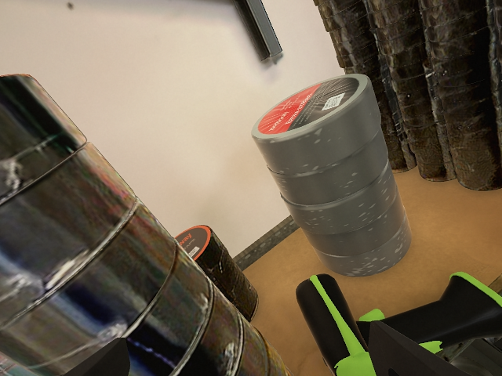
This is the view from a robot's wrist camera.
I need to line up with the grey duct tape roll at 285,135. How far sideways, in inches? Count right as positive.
1.6
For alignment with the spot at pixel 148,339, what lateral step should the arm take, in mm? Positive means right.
-63
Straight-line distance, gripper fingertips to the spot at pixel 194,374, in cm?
12.8
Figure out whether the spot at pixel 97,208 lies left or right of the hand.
left
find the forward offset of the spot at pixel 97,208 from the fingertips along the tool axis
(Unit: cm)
7.2
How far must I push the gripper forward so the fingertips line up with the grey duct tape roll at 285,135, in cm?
21.2
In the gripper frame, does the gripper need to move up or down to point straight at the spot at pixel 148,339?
down
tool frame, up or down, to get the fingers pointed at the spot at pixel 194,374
down
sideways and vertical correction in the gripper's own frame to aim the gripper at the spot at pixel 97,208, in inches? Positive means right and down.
[-3.5, -1.0]
